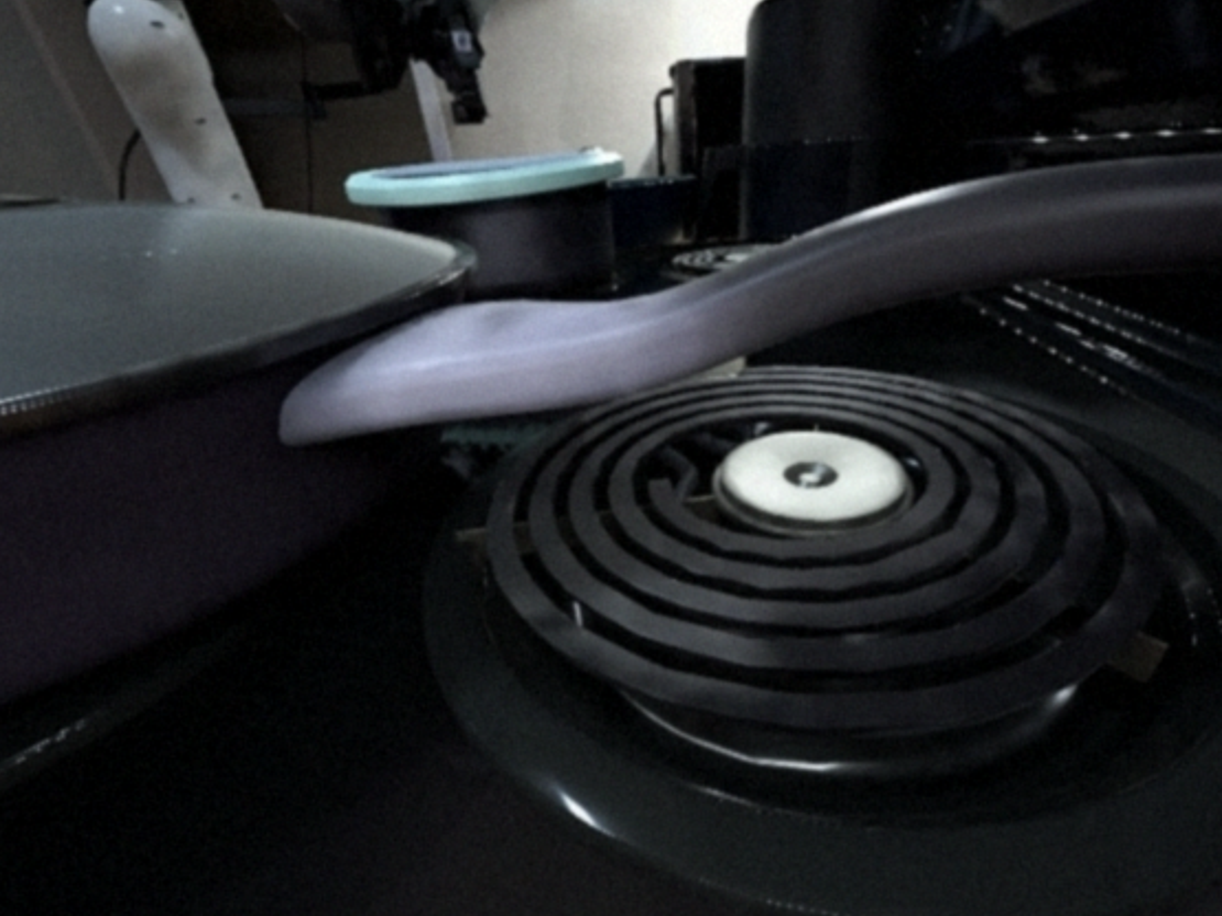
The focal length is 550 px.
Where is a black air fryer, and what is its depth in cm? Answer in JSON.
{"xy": [835, 23], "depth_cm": 56.9}
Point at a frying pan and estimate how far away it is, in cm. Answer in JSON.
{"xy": [100, 500], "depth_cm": 9.4}
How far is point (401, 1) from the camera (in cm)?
61.6
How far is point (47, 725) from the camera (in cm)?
11.8
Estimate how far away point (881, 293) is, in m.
0.094
